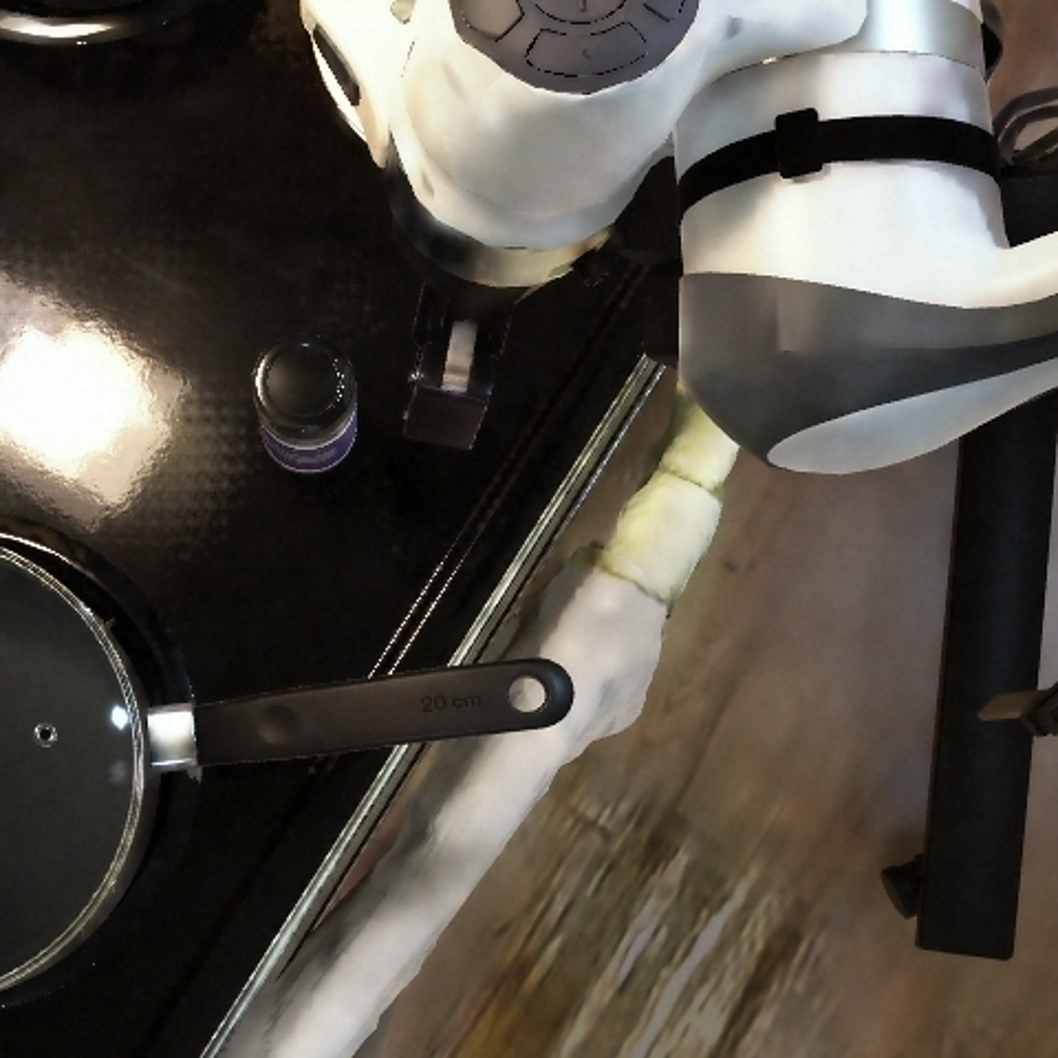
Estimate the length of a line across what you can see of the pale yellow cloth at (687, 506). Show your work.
Real span ≈ 4.2 cm
Endpoints: (642, 487), (718, 520)
Span in the image = √((718 - 642)² + (520 - 487)²) = 83 px
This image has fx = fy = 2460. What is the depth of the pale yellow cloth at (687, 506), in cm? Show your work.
Distance = focal length · real span / span in the image = 2460 · 4.2 / 83 = 124.5 cm
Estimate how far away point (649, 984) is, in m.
2.038
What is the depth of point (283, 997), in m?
1.215
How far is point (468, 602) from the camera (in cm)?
116.5
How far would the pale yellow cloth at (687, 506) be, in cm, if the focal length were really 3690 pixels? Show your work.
Distance = focal length · real span / span in the image = 3690 · 4.2 / 83 = 186.7 cm
